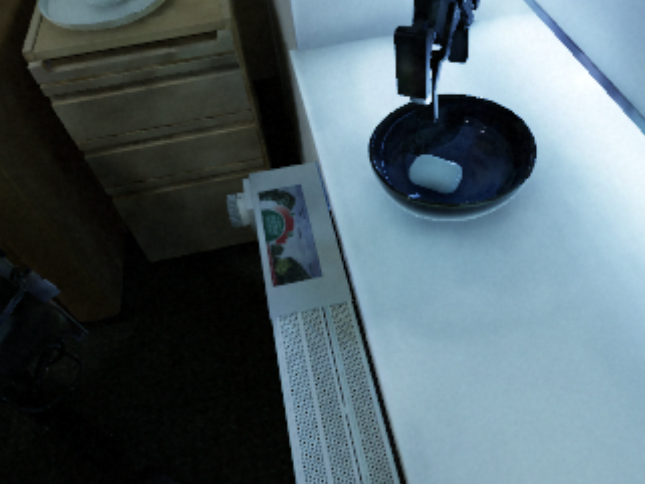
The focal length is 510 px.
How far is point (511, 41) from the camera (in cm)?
81.5
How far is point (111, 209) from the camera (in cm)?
146.7
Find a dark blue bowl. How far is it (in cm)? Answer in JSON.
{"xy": [501, 155], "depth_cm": 61.3}
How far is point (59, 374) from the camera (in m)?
1.341
